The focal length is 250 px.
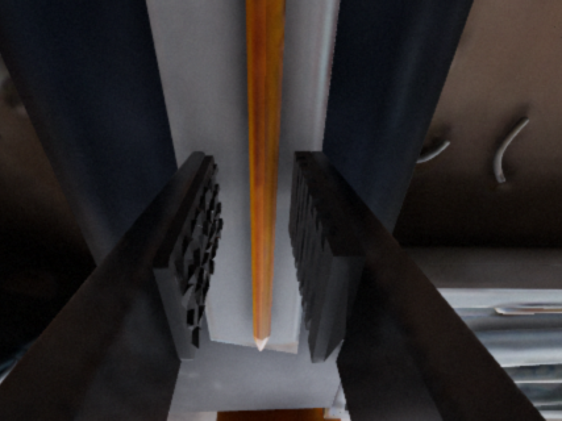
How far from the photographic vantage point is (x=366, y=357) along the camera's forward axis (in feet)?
0.10

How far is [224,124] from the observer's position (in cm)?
6.5

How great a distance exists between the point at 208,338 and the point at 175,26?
11.9 centimetres

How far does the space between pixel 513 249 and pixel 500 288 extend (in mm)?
41

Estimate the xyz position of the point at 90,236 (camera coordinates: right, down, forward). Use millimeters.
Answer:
(-66, 9, 82)

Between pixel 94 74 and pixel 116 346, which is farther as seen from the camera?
pixel 94 74

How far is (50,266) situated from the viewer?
0.438 feet

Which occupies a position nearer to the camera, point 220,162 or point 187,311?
point 187,311

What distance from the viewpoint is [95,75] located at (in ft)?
0.19

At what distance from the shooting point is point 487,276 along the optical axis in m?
0.13

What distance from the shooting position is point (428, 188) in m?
0.14

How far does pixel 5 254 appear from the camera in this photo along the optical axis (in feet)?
0.41

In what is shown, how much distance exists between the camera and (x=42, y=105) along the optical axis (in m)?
0.06

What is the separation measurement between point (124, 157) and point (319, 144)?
0.180 feet

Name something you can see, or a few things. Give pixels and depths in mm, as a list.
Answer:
- small curved rod [498, 157]: 125 mm

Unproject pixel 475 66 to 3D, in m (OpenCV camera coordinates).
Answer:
(0.076, -0.057, 0.107)

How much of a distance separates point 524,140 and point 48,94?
7.13 inches
